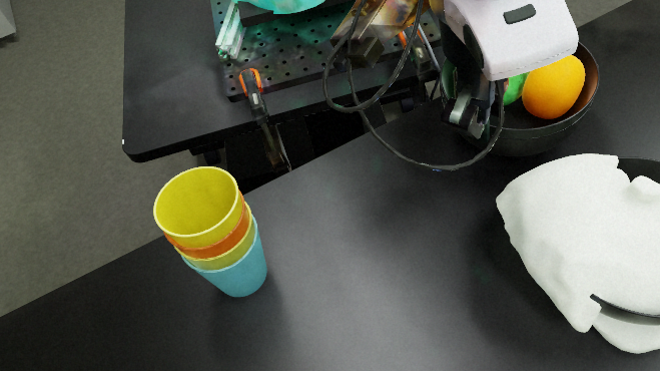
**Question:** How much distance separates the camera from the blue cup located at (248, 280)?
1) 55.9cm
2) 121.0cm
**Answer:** 1

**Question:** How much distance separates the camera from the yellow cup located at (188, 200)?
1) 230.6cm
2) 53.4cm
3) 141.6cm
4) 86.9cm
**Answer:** 2

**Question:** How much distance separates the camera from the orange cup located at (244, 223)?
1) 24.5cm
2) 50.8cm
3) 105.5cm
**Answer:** 2

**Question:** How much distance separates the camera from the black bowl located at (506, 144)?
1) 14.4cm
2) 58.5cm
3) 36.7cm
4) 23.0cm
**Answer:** 2

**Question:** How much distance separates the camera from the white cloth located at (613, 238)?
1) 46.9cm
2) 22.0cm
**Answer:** 1

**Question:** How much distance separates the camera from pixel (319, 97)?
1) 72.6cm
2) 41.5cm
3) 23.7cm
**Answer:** 1

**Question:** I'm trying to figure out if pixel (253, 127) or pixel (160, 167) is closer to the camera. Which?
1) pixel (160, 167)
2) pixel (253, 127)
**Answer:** 2

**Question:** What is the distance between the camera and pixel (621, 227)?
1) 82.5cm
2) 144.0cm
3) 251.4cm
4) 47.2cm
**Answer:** 4

